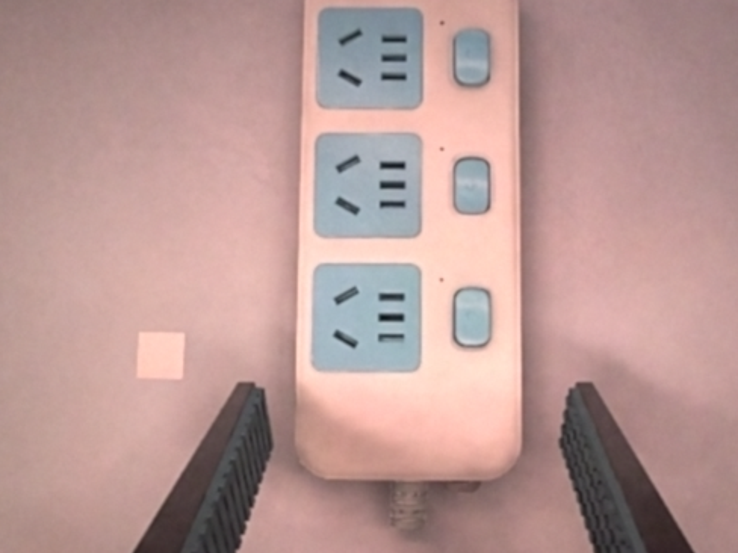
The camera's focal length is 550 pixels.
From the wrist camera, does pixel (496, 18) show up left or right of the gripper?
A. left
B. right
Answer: B. right
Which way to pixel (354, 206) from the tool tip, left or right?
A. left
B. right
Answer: A. left
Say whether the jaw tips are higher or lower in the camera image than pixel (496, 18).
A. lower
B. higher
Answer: A. lower
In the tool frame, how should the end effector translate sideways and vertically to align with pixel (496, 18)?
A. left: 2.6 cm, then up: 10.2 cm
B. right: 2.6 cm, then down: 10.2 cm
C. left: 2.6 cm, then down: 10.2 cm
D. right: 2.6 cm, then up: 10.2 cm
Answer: D. right: 2.6 cm, then up: 10.2 cm
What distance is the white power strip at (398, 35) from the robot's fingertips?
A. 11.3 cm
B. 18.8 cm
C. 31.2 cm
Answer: A. 11.3 cm
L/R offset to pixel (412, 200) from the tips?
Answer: Left: 0.1 cm.
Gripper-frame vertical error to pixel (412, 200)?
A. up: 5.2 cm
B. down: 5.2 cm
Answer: A. up: 5.2 cm
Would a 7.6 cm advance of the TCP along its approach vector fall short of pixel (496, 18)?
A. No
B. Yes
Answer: A. No
